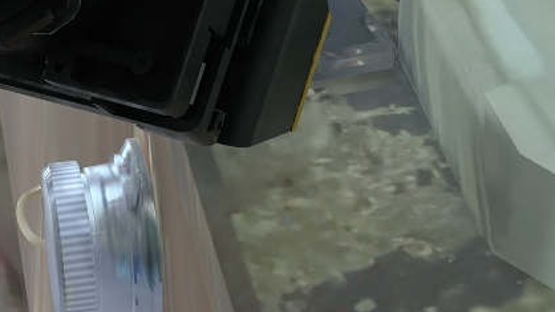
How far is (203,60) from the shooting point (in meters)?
0.408

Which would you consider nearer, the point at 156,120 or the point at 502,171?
the point at 156,120

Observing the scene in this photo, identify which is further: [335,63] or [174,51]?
[335,63]

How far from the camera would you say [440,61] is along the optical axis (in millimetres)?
489

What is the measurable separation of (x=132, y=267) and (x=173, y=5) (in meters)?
0.205

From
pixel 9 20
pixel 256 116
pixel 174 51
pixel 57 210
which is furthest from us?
pixel 57 210

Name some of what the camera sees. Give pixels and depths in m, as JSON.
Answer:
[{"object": "silver dial", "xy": [124, 248], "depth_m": 0.586}]

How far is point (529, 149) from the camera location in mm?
438

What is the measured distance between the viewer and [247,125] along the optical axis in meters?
0.421

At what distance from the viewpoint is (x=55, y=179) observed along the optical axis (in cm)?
59.1

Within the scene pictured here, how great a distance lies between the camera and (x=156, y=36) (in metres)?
0.397

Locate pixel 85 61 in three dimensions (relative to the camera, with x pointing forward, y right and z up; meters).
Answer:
(0.401, -0.046, 0.023)

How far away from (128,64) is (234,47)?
0.039 metres

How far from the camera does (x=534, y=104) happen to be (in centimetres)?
45.6

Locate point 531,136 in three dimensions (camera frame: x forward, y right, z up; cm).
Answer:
(44.3, 6.8, 0.5)

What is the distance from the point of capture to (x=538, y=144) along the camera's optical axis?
44.0cm

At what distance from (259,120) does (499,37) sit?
95 millimetres

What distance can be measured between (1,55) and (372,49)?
152mm
